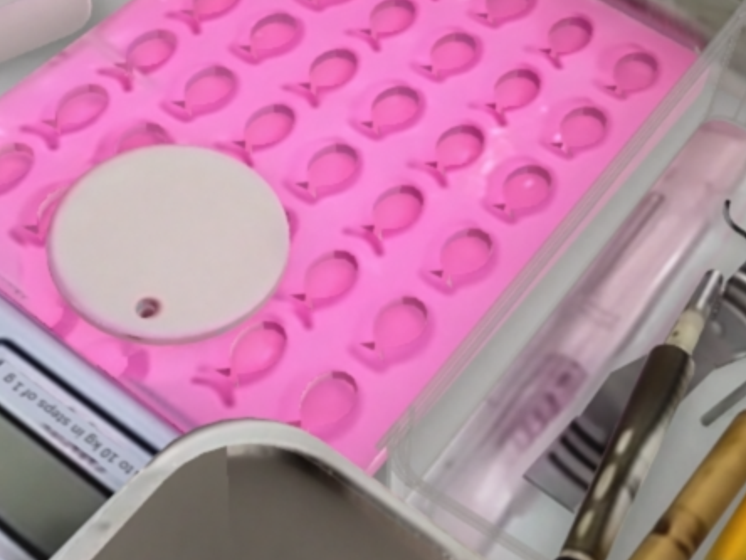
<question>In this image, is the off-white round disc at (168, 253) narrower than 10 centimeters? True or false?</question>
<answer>True</answer>
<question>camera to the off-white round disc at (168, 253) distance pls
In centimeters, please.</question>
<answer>35.7 centimeters</answer>
